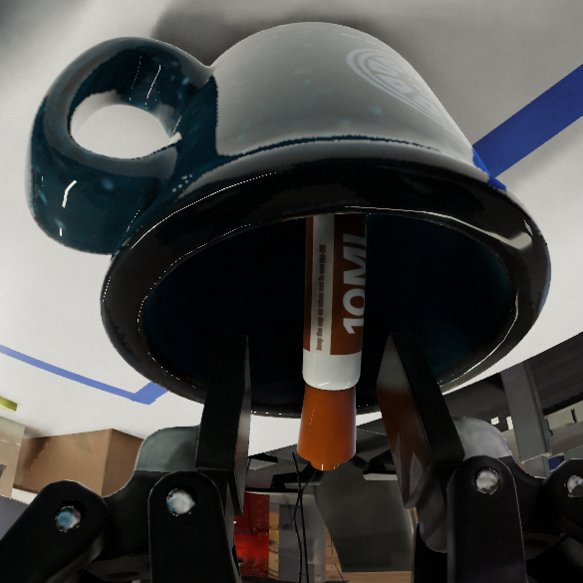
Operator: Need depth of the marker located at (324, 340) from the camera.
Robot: 4.0 inches.
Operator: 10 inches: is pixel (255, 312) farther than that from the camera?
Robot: No.
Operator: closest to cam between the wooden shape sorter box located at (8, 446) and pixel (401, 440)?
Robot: Pixel (401, 440).
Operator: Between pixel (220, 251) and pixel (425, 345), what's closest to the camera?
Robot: Pixel (425, 345).
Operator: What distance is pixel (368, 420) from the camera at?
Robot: 17.3 inches.
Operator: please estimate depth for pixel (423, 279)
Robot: 4.9 inches.
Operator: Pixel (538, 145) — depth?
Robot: 5.5 inches.
